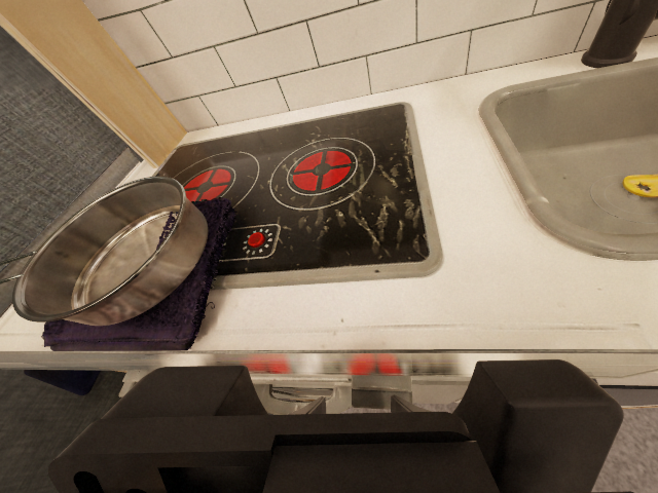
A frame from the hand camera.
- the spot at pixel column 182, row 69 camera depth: 28 centimetres
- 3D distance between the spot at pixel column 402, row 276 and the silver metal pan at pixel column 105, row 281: 19 centimetres
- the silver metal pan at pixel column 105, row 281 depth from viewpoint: 18 centimetres
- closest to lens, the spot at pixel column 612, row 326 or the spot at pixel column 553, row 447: The spot at pixel column 553, row 447
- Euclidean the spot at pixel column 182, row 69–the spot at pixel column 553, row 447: 38 centimetres
